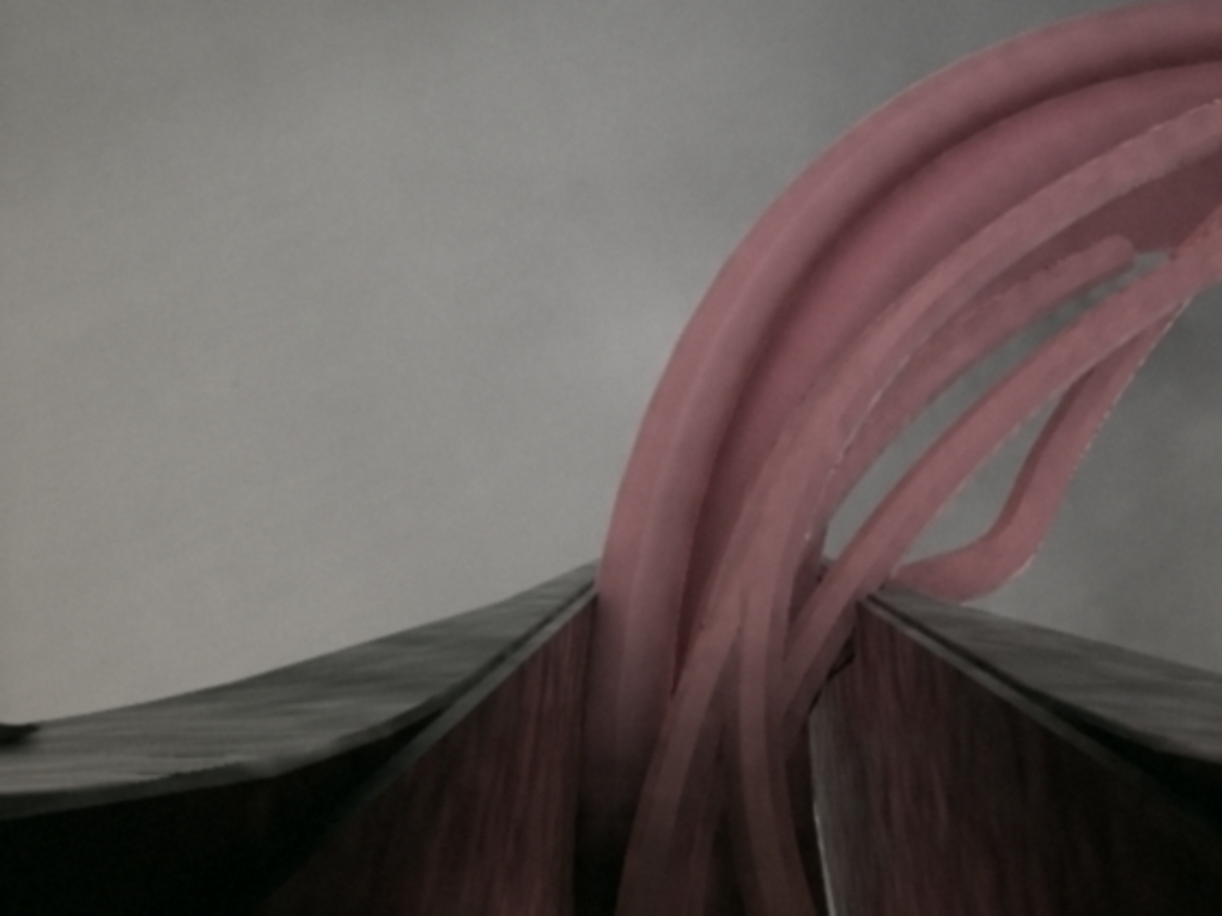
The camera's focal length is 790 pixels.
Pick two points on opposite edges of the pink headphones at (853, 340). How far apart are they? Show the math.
Physical size ≈ 3.9 cm
Opposite edges: (740, 241), (1052, 516)
Size in the image = sqrt((1052 - 740)^2 + (516 - 241)^2) = 416 px
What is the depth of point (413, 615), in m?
0.175
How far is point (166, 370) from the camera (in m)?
0.189
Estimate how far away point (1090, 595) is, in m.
0.175
